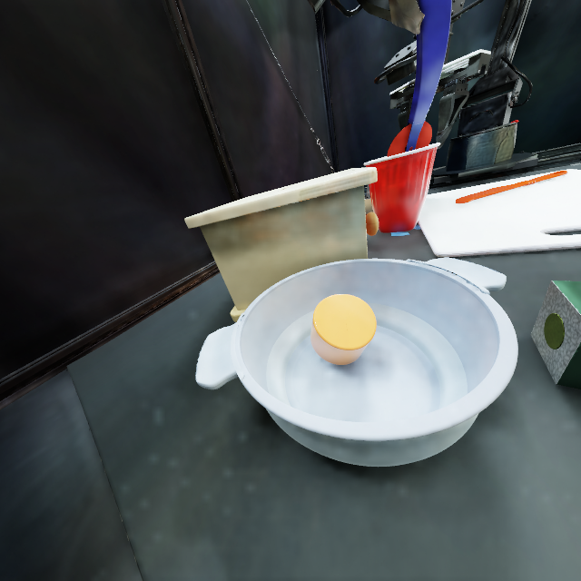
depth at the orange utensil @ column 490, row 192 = 361 millimeters.
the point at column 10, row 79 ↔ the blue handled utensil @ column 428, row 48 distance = 414 millimeters.
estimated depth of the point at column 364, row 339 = 103 millimeters.
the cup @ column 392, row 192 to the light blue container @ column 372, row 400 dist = 294 millimeters.
